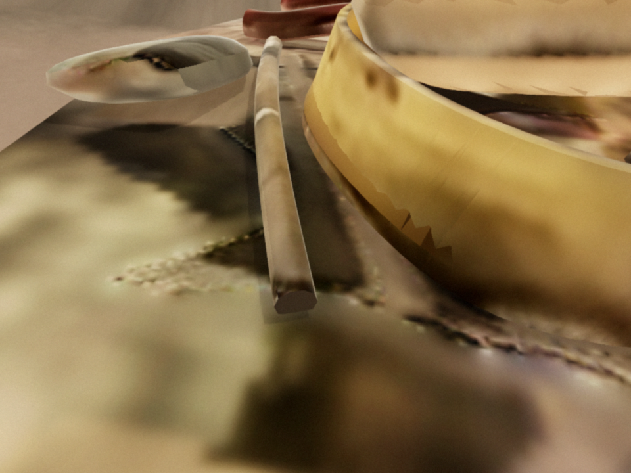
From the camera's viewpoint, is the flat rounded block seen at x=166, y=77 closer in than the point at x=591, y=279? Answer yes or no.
no
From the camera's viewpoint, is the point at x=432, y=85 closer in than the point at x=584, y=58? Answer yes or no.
no
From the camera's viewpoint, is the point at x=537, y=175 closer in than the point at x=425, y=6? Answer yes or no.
yes
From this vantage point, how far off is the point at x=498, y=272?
about 0.091m
